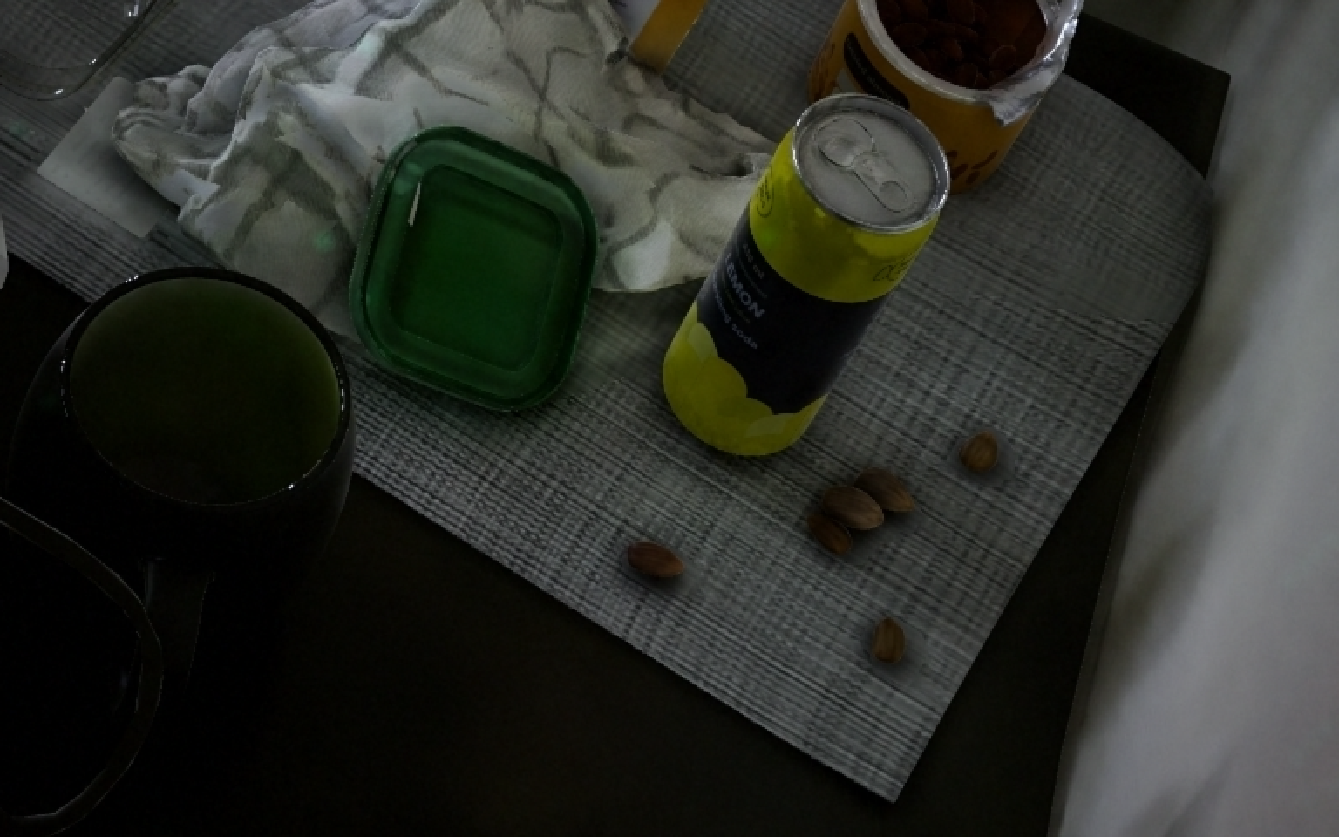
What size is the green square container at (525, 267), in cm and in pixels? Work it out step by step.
Real size ≈ 9.0 cm
Edge pixels: (440, 390), (509, 146)
Apparent size = √((509 - 440)² + (390 - 146)²) = 254 px
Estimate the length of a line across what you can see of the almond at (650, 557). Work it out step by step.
Real size ≈ 2.1 cm
Edge pixels: (626, 552), (685, 566)
Apparent size = √((685 - 626)² + (566 - 552)²) = 61 px
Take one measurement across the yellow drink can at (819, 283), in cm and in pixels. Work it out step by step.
Real size ≈ 5.6 cm
Edge pixels: (730, 235), (878, 315)
Apparent size = √((878 - 730)² + (315 - 235)²) = 168 px
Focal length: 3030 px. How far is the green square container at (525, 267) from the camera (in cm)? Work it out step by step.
Depth = focal length · real size / apparent size = 3030 · 9.0 / 254 = 107.4 cm
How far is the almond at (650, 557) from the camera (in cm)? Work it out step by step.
Depth = focal length · real size / apparent size = 3030 · 2.1 / 61 = 104.3 cm
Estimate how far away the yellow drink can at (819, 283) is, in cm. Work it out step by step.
Depth = focal length · real size / apparent size = 3030 · 5.6 / 168 = 101.0 cm
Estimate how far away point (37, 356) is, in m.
1.02
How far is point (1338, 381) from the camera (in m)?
0.95
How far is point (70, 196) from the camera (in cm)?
105.6
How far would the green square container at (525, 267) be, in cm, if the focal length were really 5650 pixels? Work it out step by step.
Depth = focal length · real size / apparent size = 5650 · 9.0 / 254 = 200.2 cm
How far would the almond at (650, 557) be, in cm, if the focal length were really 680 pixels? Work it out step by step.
Depth = focal length · real size / apparent size = 680 · 2.1 / 61 = 23.4 cm
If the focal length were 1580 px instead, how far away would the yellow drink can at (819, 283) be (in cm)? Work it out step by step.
Depth = focal length · real size / apparent size = 1580 · 5.6 / 168 = 52.7 cm
